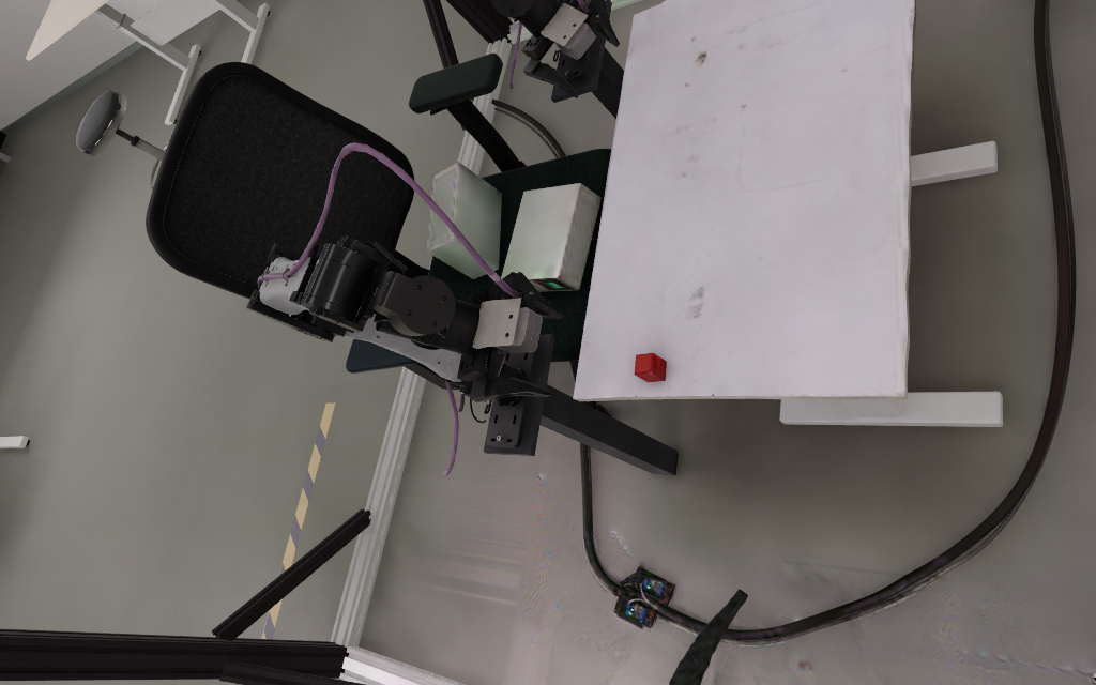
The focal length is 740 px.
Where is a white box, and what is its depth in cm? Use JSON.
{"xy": [554, 246], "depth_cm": 141.9}
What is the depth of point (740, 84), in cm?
122.4
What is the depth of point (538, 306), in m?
0.849
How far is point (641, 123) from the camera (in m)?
1.332
